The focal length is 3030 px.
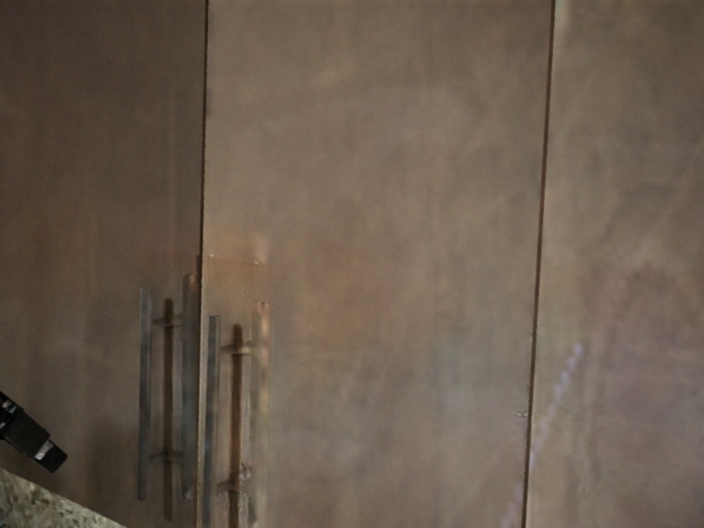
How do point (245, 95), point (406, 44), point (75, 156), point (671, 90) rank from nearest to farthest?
point (671, 90)
point (406, 44)
point (245, 95)
point (75, 156)

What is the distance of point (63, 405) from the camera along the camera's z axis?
2.836 meters

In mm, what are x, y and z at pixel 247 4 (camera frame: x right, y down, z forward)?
(-88, -218, 2541)

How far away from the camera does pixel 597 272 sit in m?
2.296

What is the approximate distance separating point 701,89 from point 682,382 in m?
0.223

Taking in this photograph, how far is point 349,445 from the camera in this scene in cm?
254.3

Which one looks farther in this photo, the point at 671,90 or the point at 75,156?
the point at 75,156

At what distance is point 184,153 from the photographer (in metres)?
2.637

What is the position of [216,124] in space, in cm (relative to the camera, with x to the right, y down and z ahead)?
(-11.6, -12.0, 259.8)

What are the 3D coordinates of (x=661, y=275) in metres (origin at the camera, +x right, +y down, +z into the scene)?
(0.230, 0.009, 2.248)

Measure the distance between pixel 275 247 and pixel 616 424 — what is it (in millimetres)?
397

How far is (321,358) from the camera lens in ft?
8.365

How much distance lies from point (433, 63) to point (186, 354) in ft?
1.431

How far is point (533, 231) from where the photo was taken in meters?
2.338

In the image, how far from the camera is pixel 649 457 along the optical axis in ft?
7.512

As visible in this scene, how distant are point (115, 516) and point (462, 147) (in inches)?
24.31

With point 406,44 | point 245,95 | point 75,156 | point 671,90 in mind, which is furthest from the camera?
point 75,156

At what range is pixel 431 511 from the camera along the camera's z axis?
248.1 cm

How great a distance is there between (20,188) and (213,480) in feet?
1.213

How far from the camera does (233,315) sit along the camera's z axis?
8.618 feet

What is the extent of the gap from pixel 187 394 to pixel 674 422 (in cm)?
57.8

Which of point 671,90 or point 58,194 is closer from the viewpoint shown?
point 671,90

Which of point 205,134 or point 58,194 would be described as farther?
point 58,194
